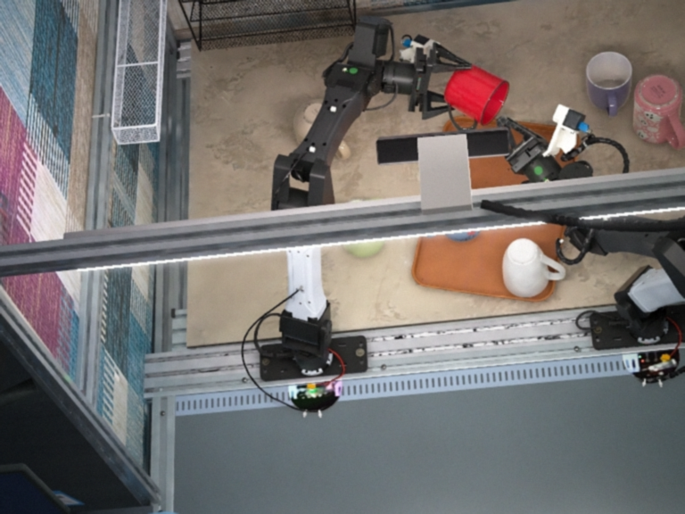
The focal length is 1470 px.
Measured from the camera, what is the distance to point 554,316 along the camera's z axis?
2691mm

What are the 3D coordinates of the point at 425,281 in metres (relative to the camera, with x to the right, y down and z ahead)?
(0.154, 0.046, 2.754)

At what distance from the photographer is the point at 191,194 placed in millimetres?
2921

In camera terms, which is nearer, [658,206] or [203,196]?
[658,206]

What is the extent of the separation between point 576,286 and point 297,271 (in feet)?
1.782

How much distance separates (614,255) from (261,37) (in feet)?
2.689

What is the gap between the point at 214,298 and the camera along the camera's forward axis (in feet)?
9.208

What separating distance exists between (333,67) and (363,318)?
48.2 cm

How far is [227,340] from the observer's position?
276.2cm

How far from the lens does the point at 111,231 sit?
1.846 meters

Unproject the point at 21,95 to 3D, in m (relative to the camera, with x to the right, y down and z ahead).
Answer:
(-0.472, -0.238, 2.167)

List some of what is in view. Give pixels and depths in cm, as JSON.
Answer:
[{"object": "red mug", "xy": [486, 88], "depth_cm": 256.0}, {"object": "pink mug", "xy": [652, 88], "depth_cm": 273.9}, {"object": "white wire basket", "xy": [164, 7], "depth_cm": 269.2}, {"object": "purple mug", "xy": [601, 70], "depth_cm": 287.3}, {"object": "black wire mesh shelf", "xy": [200, 20], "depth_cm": 287.4}, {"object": "white mug", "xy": [531, 282], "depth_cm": 266.0}]

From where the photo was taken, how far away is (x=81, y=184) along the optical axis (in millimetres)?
2459

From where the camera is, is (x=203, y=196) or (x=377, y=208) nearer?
(x=377, y=208)

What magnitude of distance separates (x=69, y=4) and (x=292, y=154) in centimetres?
46.1

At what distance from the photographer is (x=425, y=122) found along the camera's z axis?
2.918 metres

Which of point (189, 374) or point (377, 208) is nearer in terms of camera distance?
point (377, 208)

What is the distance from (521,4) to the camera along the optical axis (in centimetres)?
301.5
